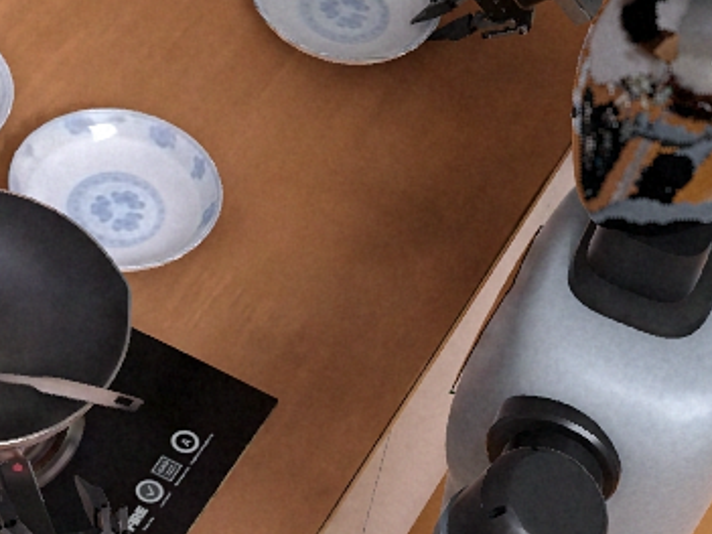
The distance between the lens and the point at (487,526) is 1.9 m.
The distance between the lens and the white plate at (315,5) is 2.9 m.
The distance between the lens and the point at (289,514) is 2.5 m.
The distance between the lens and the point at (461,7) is 2.9 m.
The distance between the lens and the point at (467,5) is 2.9 m.
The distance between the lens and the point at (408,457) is 3.2 m.
